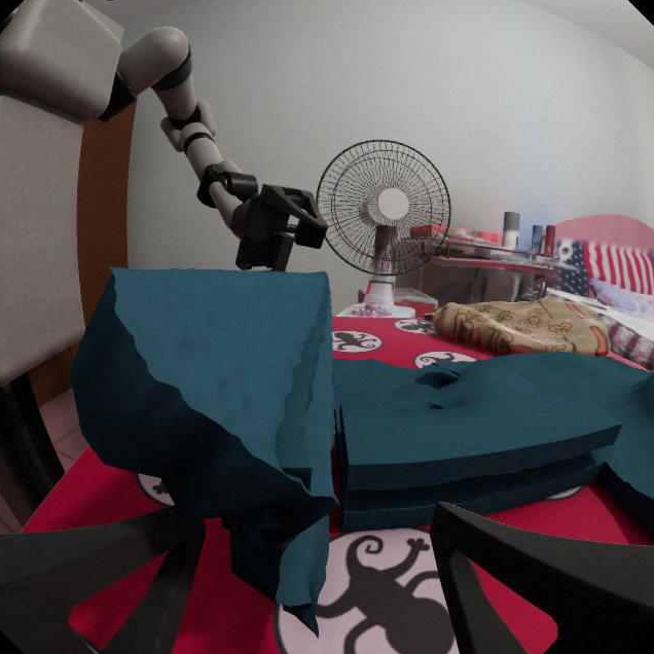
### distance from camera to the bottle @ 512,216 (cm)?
~128.0 cm

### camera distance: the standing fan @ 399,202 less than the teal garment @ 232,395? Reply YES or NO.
NO

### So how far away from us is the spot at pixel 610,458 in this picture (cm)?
~17.0 cm

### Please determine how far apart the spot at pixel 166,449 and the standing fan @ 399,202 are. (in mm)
~862 mm

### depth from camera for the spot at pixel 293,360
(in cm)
~8.4 cm

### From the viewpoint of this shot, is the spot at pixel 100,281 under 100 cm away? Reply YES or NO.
NO

